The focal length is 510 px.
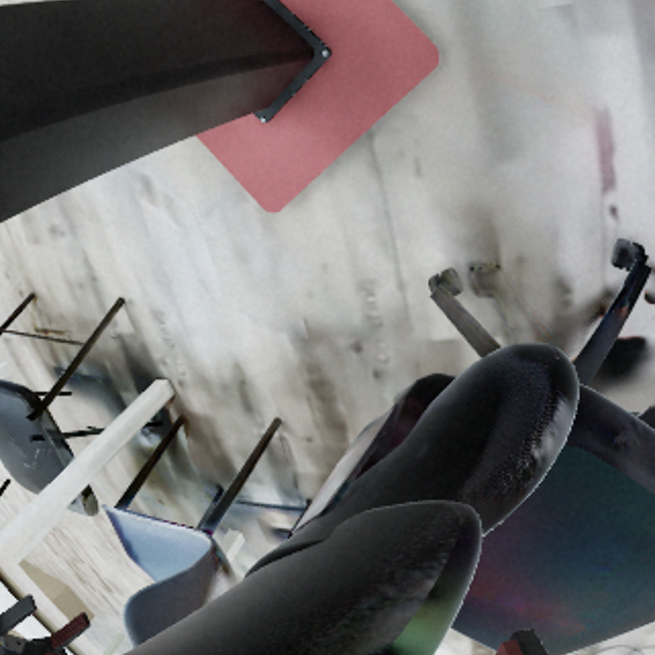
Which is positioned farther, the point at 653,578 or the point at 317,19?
the point at 317,19

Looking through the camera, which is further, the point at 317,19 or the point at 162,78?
the point at 317,19

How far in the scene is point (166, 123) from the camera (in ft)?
1.762

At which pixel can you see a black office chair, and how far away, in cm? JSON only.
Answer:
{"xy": [441, 484], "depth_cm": 43.2}

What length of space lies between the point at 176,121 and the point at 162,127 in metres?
0.028

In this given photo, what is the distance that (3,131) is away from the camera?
286 mm

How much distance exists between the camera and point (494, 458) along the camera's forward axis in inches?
16.72

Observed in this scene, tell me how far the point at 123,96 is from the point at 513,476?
475 mm

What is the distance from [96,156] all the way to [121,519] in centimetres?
98.5

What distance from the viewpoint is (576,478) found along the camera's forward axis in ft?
1.693

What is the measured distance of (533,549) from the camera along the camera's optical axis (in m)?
0.610

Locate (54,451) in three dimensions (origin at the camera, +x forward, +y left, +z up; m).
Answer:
(1.139, 0.684, -0.333)

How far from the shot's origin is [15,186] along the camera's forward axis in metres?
0.364

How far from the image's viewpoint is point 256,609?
300 mm

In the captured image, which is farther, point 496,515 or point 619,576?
point 619,576

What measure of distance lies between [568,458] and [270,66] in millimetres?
632

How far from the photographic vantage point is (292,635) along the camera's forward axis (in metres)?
0.241

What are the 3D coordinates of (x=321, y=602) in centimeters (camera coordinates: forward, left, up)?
(27.6, -0.1, -16.5)
